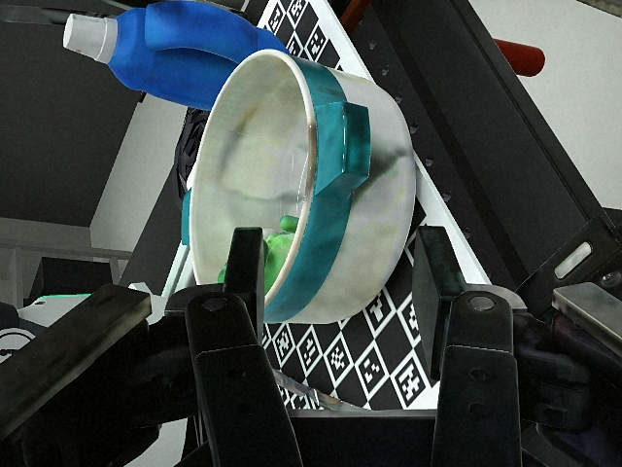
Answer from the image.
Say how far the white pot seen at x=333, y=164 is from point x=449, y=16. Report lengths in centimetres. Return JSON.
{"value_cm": 17.6}
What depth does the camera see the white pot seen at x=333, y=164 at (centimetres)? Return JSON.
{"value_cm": 27.2}
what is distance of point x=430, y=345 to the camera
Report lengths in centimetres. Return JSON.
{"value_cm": 16.1}
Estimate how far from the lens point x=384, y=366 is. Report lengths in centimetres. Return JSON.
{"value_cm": 32.4}
